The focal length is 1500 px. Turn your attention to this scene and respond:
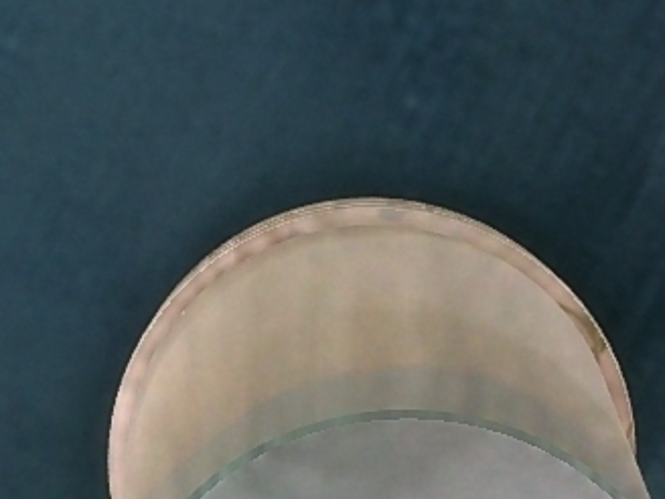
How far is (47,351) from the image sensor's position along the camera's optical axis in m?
0.218

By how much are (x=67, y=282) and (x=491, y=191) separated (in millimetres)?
62

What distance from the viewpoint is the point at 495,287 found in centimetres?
18.0

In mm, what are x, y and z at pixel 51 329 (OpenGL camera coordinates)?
(-41, -12, -217)

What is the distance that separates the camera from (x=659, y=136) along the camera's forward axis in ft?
0.695

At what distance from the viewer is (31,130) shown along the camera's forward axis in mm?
213

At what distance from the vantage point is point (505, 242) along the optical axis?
20.1 cm

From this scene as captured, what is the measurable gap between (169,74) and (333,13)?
0.024 m

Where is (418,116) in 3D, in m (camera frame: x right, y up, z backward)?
(0.012, 0.019, -0.212)

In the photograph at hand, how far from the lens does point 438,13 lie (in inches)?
8.24

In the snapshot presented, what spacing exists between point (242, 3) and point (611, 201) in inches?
2.32

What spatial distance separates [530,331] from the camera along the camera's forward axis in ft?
0.546

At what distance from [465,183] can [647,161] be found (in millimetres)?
26

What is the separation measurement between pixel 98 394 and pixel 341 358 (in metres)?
0.084

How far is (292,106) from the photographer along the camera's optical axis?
0.212 m

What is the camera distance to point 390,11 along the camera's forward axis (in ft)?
0.687

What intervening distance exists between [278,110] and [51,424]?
0.057 metres

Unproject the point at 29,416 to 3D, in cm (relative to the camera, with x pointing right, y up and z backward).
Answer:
(-4.5, -2.5, -21.9)
